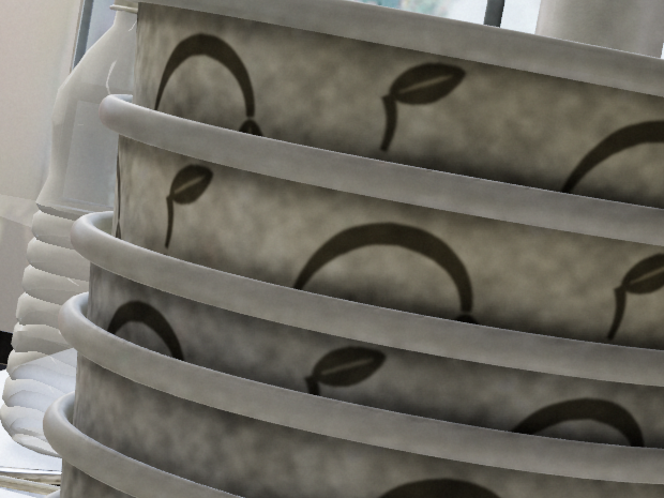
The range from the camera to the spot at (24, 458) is 88.2 centimeters.
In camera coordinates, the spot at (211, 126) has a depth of 23.2 centimeters.
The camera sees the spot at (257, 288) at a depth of 22.7 centimeters.
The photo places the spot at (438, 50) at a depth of 22.1 centimeters.
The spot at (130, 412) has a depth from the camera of 24.2 centimeters.
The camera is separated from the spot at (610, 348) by 22.6 centimeters.
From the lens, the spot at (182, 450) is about 23.5 centimeters away.
